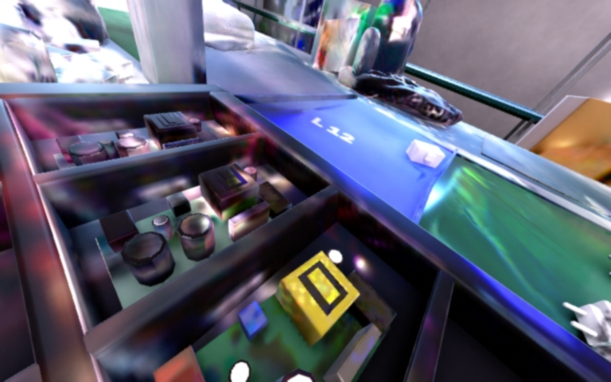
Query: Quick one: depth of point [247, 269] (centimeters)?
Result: 7.6 cm
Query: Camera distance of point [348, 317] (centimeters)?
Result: 8.0 cm
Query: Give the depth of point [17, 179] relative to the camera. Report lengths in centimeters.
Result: 7.1 cm
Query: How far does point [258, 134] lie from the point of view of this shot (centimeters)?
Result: 14.0 cm
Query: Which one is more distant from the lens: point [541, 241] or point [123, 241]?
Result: point [541, 241]
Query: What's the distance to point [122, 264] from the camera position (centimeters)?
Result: 7.3 cm
